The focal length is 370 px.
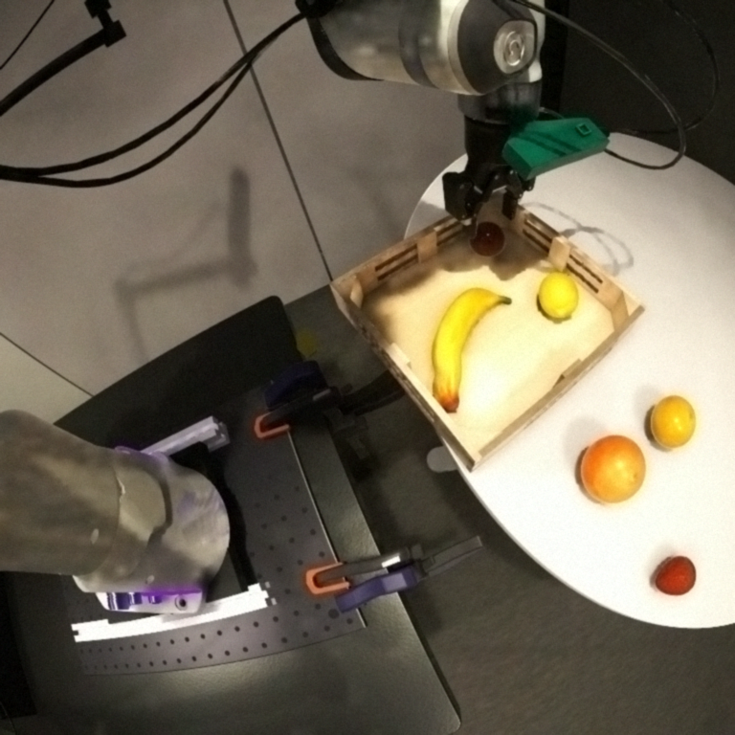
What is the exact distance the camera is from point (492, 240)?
0.469m

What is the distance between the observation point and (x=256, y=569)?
1.151 ft

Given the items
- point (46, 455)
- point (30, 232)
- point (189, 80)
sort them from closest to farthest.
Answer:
1. point (46, 455)
2. point (189, 80)
3. point (30, 232)

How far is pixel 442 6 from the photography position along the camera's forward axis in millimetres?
162

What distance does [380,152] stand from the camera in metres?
1.095

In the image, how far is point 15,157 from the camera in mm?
557

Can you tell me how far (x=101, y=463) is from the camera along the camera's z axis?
21.6 cm

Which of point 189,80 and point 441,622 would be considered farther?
point 441,622

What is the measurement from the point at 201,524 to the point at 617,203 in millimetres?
789

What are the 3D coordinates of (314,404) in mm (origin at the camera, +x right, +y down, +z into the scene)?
(-56, 39, 390)

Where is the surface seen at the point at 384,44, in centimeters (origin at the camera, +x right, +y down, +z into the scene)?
(1.3, -24.2, 20.6)

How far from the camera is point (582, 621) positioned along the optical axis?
2.607ft

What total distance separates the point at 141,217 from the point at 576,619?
177.0 centimetres

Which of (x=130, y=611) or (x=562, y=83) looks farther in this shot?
(x=562, y=83)

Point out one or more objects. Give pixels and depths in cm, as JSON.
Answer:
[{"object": "dark red plum toy", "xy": [491, 233], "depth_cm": 46.8}, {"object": "yellow banana toy", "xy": [459, 313], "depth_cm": 42.6}, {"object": "red strawberry toy", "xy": [679, 570], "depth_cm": 24.6}, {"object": "yellow round fruit", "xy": [671, 411], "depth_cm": 31.1}, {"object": "yellow lemon toy", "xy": [552, 291], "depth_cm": 40.8}, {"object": "orange fruit toy", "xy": [619, 461], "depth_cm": 29.0}]

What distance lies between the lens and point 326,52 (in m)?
0.240

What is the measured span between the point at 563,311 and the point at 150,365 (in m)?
0.596

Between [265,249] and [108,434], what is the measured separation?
0.921m
